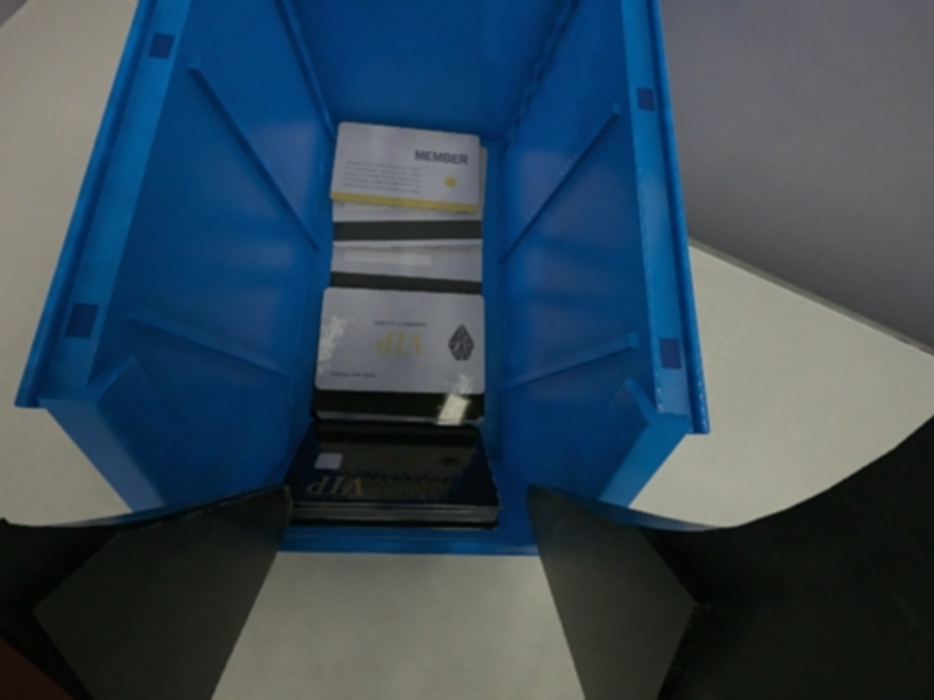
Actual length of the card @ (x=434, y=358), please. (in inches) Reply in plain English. Measured end to end, the card @ (x=434, y=358) is approximately 3 inches.
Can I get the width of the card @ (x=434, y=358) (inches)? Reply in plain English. The span of the card @ (x=434, y=358) from edge to edge is 2 inches.
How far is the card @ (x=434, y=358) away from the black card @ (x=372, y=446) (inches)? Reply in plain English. Measured in 3D, the distance from the card @ (x=434, y=358) to the black card @ (x=372, y=446) is 2 inches.
